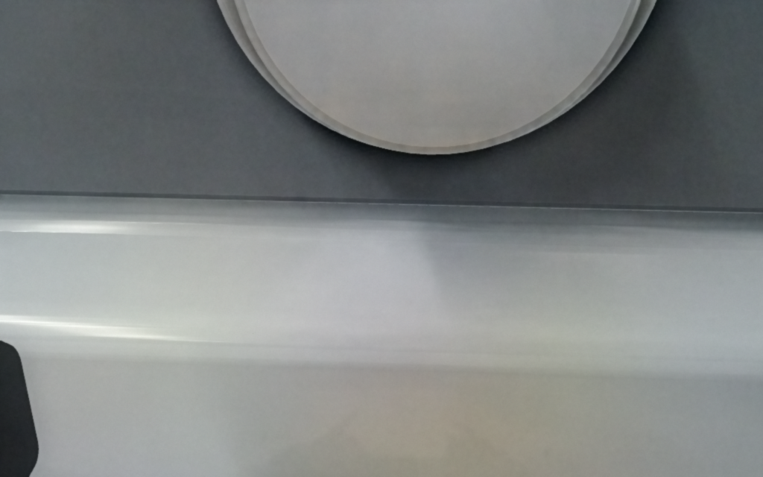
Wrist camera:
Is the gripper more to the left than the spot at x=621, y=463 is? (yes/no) yes
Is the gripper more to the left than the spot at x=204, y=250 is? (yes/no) no
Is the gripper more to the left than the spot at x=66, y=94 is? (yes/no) no
